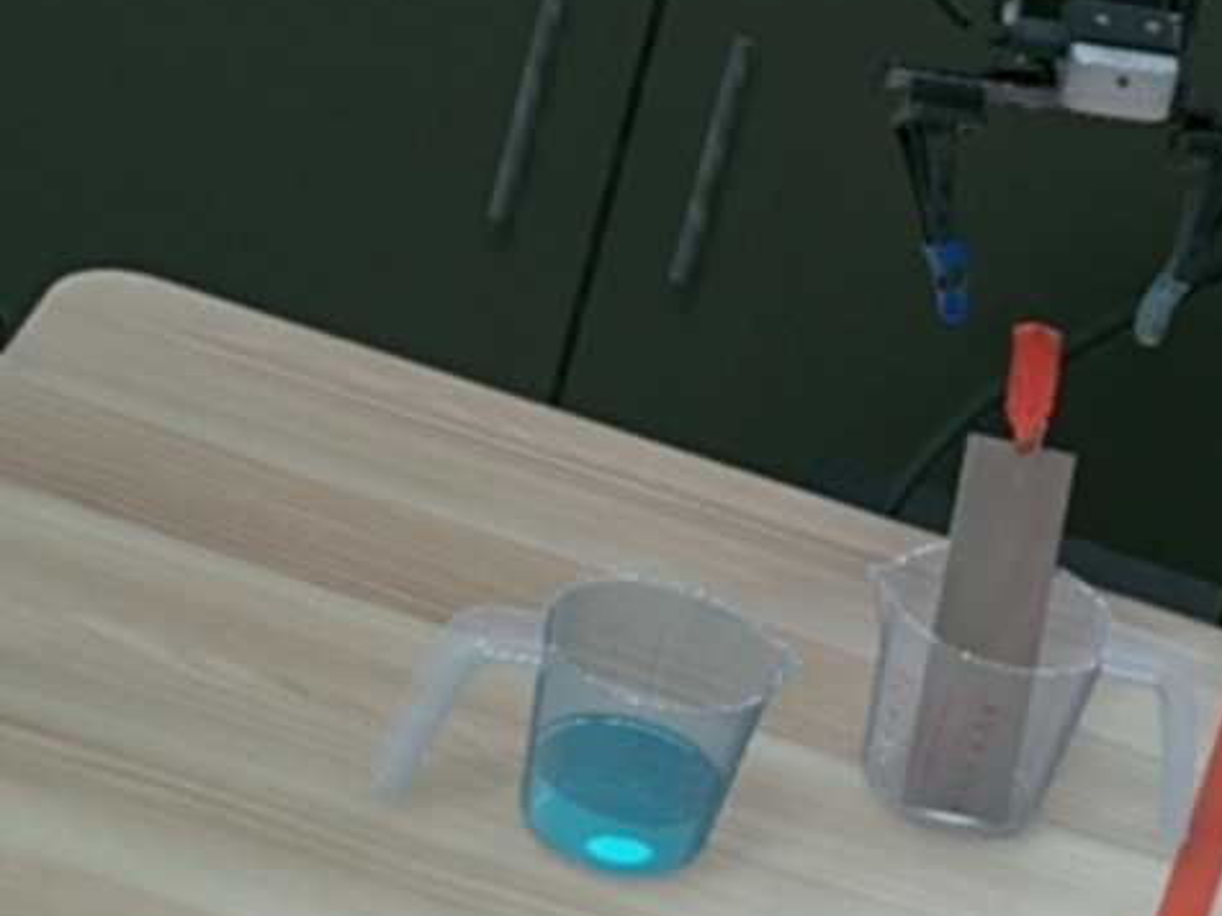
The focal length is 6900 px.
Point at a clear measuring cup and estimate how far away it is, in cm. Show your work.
Pixel: (657, 706)
Edges: (432, 640), (730, 789)
Span in the image = √((730 - 432)² + (789 - 640)²) = 333 px
Physical span ≈ 12.7 cm
Depth = focal length × physical span / span in the image = 6900 × 12.7 / 333 = 263.2 cm
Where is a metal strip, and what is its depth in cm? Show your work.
Pixel: (1025, 526)
Edges: (960, 483), (1067, 503)
Span in the image = √((1067 - 960)² + (503 - 483)²) = 109 px
Physical span ≈ 4.4 cm
Depth = focal length × physical span / span in the image = 6900 × 4.4 / 109 = 278.5 cm
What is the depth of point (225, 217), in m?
3.63
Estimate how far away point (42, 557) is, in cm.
273.2
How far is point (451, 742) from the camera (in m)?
2.69
